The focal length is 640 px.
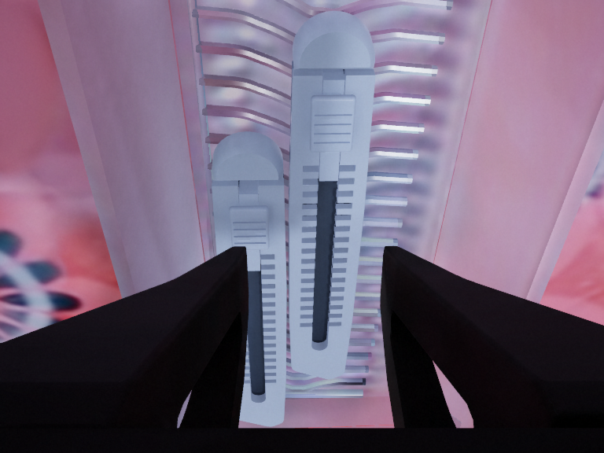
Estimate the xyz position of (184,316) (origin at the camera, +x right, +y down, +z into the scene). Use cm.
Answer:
(-1.3, 1.0, 7.3)

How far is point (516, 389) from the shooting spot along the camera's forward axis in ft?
0.187

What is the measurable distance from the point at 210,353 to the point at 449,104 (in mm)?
132

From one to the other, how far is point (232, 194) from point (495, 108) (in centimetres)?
8.0

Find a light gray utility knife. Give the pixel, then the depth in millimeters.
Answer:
[325,197], 202 millimeters

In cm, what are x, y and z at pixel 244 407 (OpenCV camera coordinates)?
(-2.4, 7.8, 27.6)

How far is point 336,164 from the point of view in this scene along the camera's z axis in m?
0.186

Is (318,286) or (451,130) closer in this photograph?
(451,130)

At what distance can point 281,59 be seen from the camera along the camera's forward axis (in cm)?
18.0

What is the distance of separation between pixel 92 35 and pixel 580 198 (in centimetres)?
11.7

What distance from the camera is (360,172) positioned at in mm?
189

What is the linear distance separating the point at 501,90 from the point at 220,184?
0.275ft

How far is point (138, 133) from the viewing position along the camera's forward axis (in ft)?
0.529

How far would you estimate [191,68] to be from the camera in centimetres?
18.1

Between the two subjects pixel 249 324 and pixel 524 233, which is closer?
pixel 524 233

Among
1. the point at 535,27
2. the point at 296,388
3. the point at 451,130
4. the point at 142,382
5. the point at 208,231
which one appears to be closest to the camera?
the point at 142,382

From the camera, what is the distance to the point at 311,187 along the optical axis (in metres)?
0.192

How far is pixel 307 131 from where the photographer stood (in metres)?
0.178
